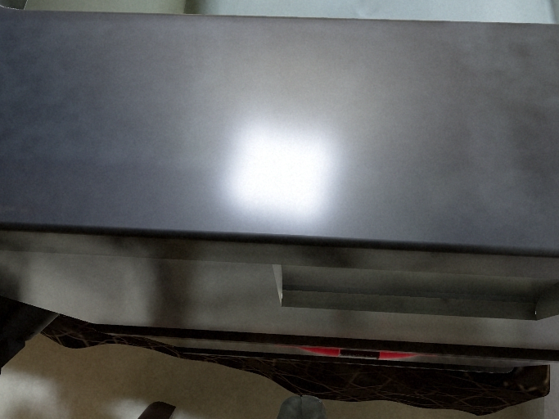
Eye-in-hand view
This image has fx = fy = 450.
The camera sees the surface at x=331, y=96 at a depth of 3.1 inches.
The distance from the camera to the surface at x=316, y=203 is 2.8 inches.
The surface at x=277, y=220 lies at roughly 2.8 inches from the camera.
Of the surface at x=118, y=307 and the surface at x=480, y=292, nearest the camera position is the surface at x=480, y=292.
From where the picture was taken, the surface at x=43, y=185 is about 3.0 inches away.
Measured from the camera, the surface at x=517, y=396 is 16.1 inches away.
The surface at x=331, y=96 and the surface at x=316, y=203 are 0.8 inches apart.
